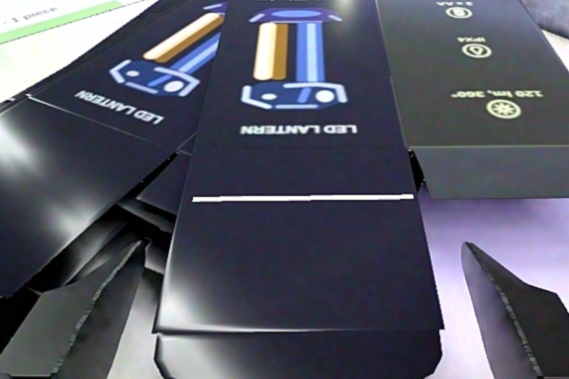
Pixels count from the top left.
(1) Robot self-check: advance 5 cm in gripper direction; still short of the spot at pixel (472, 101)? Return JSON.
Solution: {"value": true}
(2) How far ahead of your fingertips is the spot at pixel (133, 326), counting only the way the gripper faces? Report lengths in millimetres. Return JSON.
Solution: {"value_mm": 7}
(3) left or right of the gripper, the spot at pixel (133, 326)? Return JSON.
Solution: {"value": "left"}
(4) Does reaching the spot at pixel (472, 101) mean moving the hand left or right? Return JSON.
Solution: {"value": "right"}
